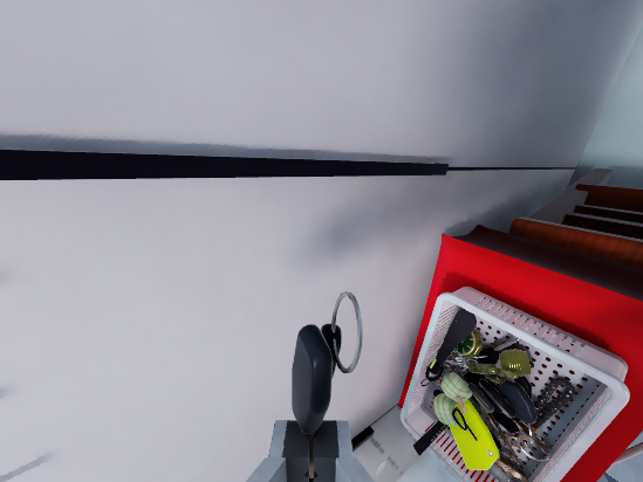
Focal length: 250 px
left-right and up-down from the gripper axis to the keychain at (x=474, y=456): Right by 19.2 centimetres and down by 21.4 centimetres.
fingertip approach distance the keychain at (x=474, y=456): 14.6 centimetres.
fingertip distance (the car keys at (x=491, y=401)): 28.5 centimetres.
fingertips to the white plastic basket at (x=602, y=406): 24.3 centimetres.
